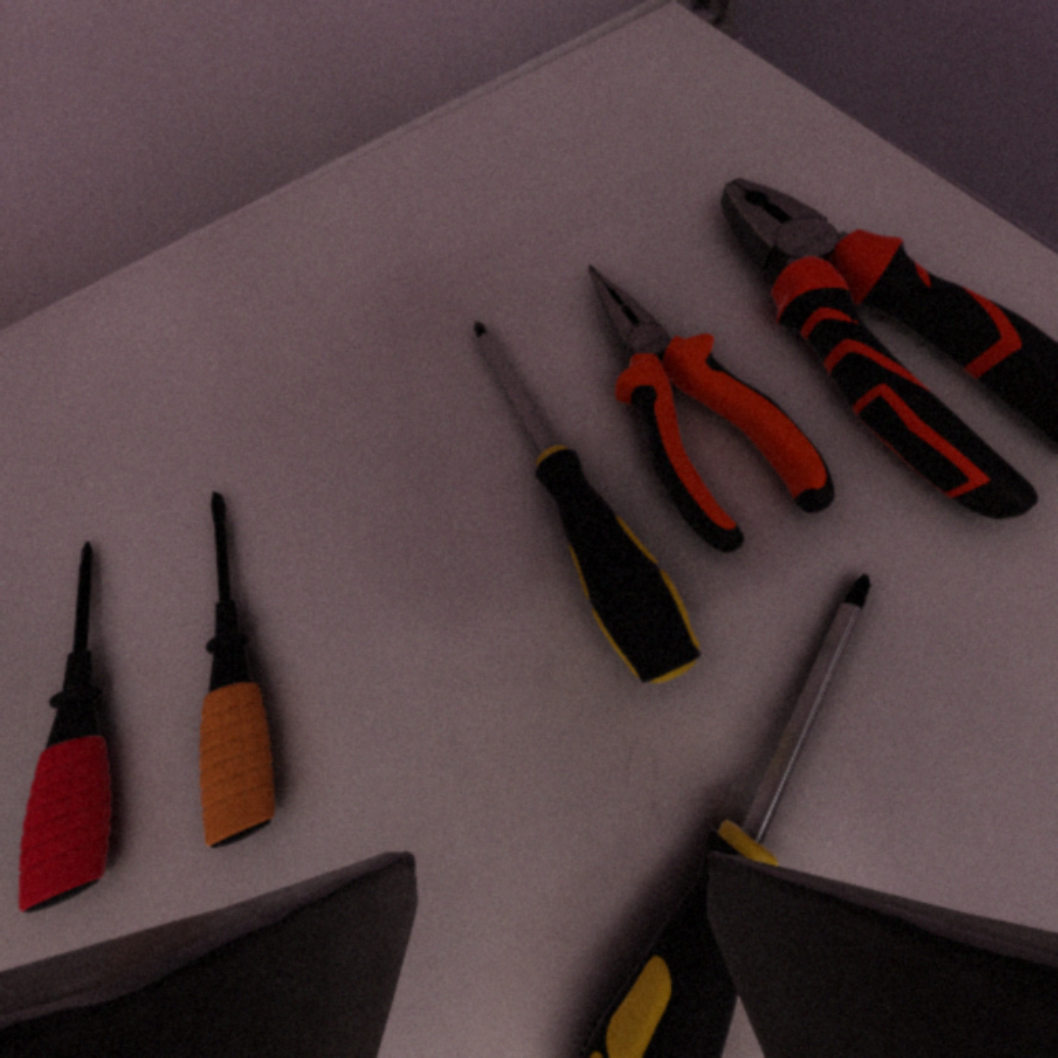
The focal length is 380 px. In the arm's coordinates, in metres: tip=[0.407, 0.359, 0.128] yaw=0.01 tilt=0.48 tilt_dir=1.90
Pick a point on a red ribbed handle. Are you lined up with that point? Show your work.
Red ribbed handle: pixel (57, 830)
Where the gripper would land: (580, 746)
Gap right in the image ≈ -0.200 m
Gap up in the image ≈ -0.030 m
Image right, in the arm's axes = (cos(yaw), sin(yaw)) = (cos(0.01), sin(0.01)) = (1.000, 0.010)
Image up, in the arm's axes = (-sin(yaw), cos(yaw)) = (-0.010, 1.000)
Move = gap right · image right + gap up · image up = -0.200 · (1.000, 0.010) + (-0.030) · (-0.010, 1.000) = (-0.200, -0.032) m
Goal = tip + move = (0.407, 0.359) + (-0.200, -0.032) = (0.207, 0.327) m
Length of the move = √((-0.200)² + (-0.032)²) = 0.203 m
Lined up (within 0.02 m)? 0.203 ≥ 0.02, so no
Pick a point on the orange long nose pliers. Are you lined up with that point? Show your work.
Orange long nose pliers: pixel (663, 356)
Where the gripper would land: (580, 746)
Gap right in the image ≈ 0.047 m
Gap up in the image ≈ 0.166 m
Image right, in the arm's axes = (cos(yaw), sin(yaw)) = (cos(0.01), sin(0.01)) = (1.000, 0.010)
Image up, in the arm's axes = (-sin(yaw), cos(yaw)) = (-0.010, 1.000)
Move = gap right · image right + gap up · image up = 0.047 · (1.000, 0.010) + 0.166 · (-0.010, 1.000) = (0.045, 0.166) m
Goal = tip + move = (0.407, 0.359) + (0.045, 0.166) = (0.452, 0.525) m
Length of the move = √(0.045² + 0.166²) = 0.172 m
Lined up (within 0.02 m)? 0.172 ≥ 0.02, so no
